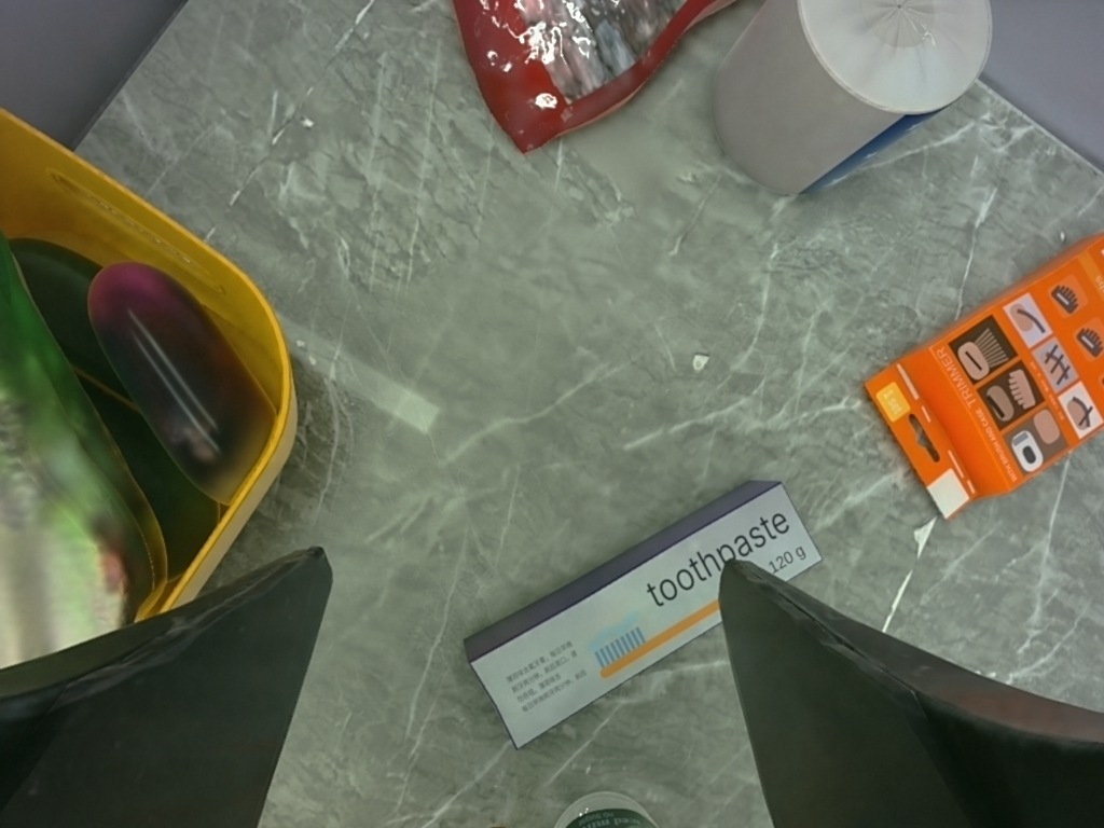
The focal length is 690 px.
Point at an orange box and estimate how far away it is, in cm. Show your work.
Pixel: (988, 414)
Endpoints: (979, 306), (1071, 449)
Size in the image = √((1071 - 979)² + (449 - 306)²) = 170 px
Real size ≈ 10.4 cm
Distance from the camera = focal length × real size / size in the image = 690 × 10.4 / 170 = 42.2 cm
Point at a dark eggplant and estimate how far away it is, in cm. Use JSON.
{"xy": [197, 421], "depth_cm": 27.0}
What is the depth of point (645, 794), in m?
0.383
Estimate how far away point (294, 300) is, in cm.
37.0
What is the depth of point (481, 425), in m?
0.383
